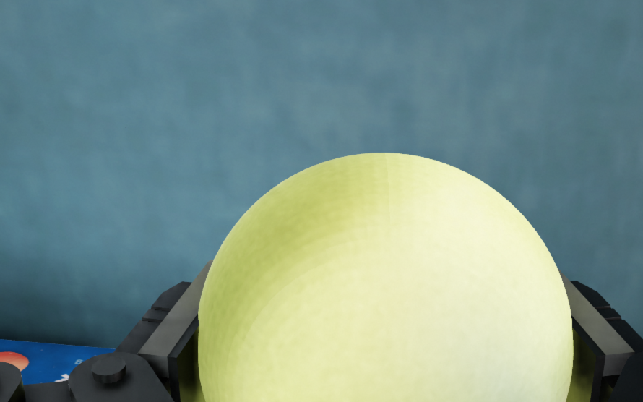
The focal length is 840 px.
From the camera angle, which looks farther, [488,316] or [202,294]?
[202,294]

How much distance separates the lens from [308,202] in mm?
133

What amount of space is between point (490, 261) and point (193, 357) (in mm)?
52

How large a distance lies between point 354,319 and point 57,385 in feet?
0.163

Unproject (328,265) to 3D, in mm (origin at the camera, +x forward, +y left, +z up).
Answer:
(124, -1, -10)

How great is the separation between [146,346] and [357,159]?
4.6cm

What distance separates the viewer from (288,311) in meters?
0.124

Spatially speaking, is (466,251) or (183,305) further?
(183,305)

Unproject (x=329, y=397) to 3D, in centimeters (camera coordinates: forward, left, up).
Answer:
(12.1, -0.1, -2.8)

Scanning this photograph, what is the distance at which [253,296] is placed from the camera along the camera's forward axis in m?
0.128

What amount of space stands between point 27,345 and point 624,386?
0.241m

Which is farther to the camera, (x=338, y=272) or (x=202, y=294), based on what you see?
(x=202, y=294)

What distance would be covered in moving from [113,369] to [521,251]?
6.5cm

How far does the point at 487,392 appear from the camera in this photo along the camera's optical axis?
0.399 feet

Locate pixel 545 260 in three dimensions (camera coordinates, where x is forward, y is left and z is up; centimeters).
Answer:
(13.7, -3.7, -1.0)

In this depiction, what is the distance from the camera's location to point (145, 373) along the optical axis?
0.127 metres

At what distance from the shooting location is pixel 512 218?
13.7 centimetres

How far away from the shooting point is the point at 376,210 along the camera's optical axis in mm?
128

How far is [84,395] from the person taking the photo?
122mm

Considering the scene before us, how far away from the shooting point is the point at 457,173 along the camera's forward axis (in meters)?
0.141
